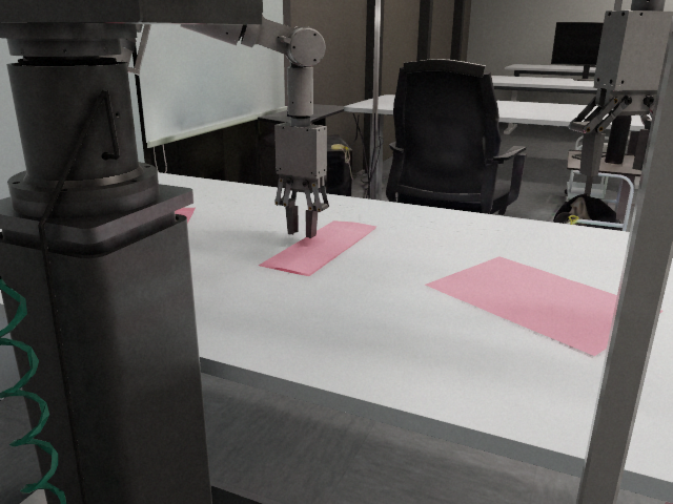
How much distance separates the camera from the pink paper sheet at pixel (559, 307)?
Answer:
900 mm
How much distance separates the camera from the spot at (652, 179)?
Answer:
422 mm
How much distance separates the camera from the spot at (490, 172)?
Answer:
2490 mm
